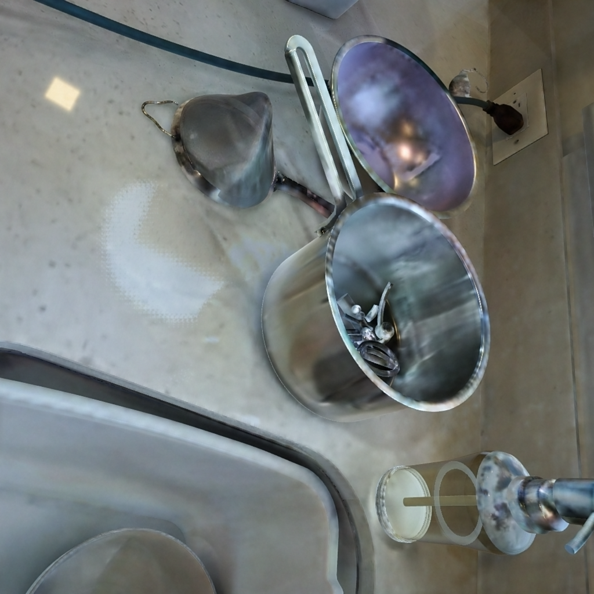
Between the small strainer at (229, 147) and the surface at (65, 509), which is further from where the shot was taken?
the surface at (65, 509)
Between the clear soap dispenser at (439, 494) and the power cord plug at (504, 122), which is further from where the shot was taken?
the power cord plug
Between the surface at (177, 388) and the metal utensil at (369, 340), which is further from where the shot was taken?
the metal utensil at (369, 340)
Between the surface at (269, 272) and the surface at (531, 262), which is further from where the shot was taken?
the surface at (531, 262)
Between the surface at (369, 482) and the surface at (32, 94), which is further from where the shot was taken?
the surface at (369, 482)
